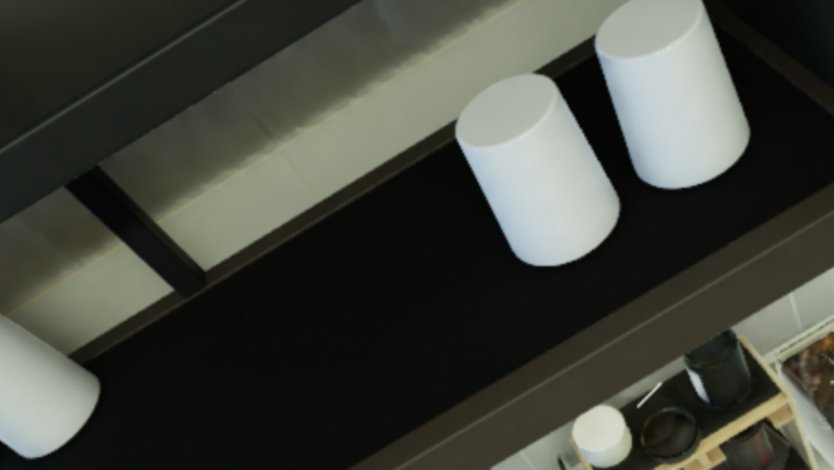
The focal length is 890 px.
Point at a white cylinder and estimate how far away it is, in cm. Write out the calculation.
Location: (499, 130)
Opposite edges: (494, 84), (582, 256)
Size in the image = sqrt((582 - 494)^2 + (256 - 84)^2) = 193 px
True size: about 13.4 cm
Depth = focal length * true size / size in the image = 890 * 13.4 / 193 = 61.8 cm
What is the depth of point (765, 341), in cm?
117.9
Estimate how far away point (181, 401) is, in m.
0.726
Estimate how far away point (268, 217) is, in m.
0.814
